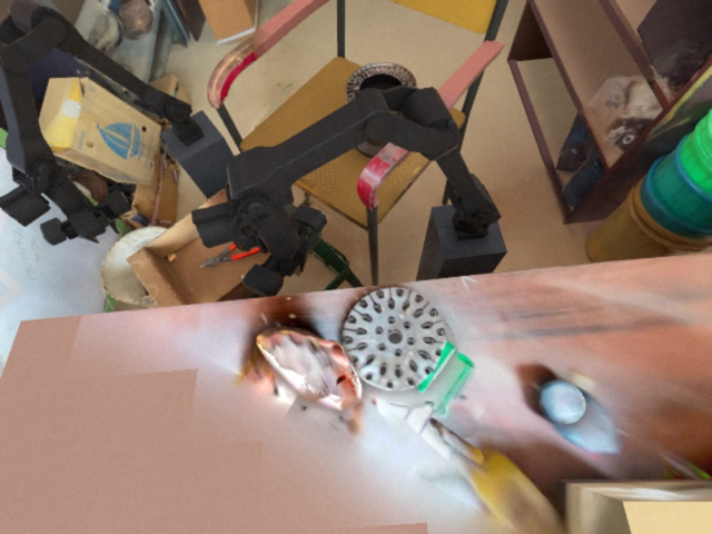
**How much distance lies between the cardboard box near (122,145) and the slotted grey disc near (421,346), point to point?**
121.1 centimetres

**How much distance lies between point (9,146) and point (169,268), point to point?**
35.8 centimetres

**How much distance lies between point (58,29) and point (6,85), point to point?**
13.1 centimetres

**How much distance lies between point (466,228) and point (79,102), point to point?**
113.1 centimetres

